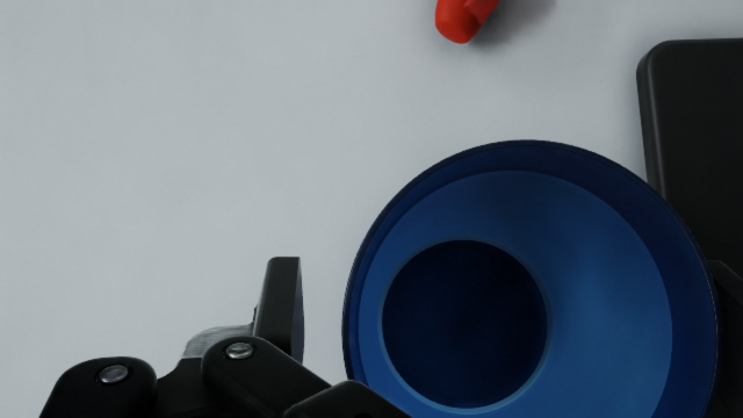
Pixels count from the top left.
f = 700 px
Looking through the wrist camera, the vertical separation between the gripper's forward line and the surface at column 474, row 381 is 0.051m down.
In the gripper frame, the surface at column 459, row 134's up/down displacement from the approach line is 0.017m up.
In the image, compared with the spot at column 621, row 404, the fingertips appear higher.
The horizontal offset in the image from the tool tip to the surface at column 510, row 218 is 0.012m right.
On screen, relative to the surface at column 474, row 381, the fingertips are higher.
